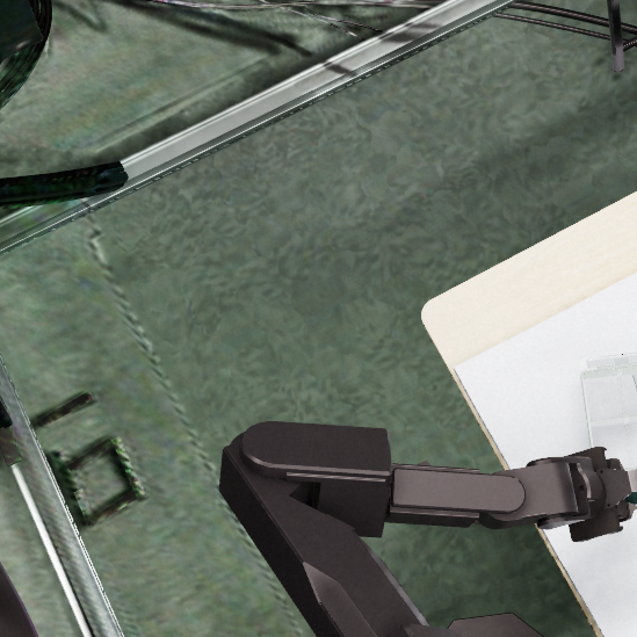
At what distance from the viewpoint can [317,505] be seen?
187.1 centimetres

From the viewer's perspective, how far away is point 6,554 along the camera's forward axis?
9.378ft

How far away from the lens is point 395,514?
1879 millimetres

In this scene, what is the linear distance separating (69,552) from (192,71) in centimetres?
87.4

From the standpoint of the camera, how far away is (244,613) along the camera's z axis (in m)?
2.792

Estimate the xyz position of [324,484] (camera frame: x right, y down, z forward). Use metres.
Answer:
(0.006, 0.180, 1.844)

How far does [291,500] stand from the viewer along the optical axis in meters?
1.819

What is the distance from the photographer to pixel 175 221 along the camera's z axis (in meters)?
2.977

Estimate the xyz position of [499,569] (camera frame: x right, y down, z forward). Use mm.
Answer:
(295, 408, 2766)

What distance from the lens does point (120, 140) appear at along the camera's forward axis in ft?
9.926

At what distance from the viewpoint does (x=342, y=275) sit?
2.920 m

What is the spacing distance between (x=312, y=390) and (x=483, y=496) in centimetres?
101.7

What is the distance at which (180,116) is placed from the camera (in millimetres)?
3025

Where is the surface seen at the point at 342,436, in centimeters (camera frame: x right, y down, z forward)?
(2.7, 13.1, 188.4)

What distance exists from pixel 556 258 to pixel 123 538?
0.977 meters

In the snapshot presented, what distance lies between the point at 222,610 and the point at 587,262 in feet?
3.057
